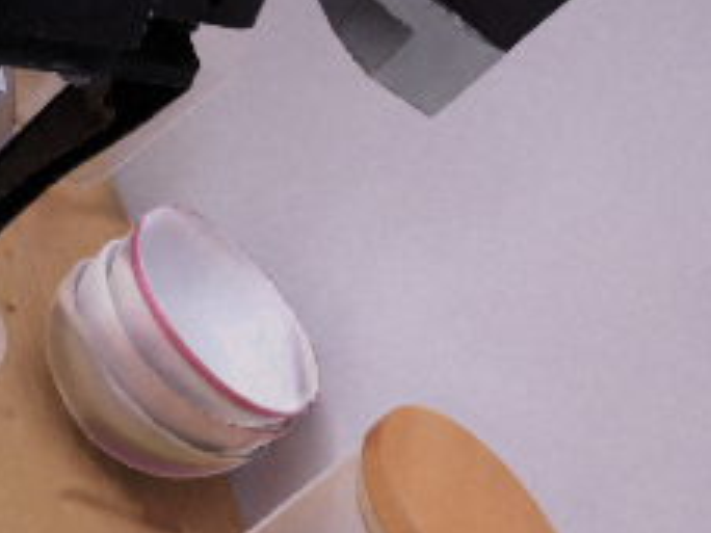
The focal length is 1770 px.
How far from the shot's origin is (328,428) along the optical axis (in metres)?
0.807

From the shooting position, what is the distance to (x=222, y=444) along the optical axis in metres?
0.743

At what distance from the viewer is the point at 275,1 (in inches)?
35.99

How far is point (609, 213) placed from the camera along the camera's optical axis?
74.9 cm

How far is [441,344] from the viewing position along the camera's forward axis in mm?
782

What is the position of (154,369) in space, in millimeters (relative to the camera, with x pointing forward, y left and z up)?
(721, 82, -42)

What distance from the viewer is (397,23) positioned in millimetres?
347

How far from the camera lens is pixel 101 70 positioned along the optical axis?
303 mm

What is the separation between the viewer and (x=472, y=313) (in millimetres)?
777

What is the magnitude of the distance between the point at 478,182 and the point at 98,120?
1.602 feet

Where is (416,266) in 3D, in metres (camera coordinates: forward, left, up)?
(0.804, -0.027, 0.000)

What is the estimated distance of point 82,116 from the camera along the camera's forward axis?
0.323m

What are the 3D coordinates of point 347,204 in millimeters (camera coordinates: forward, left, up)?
(841, 4, 29)
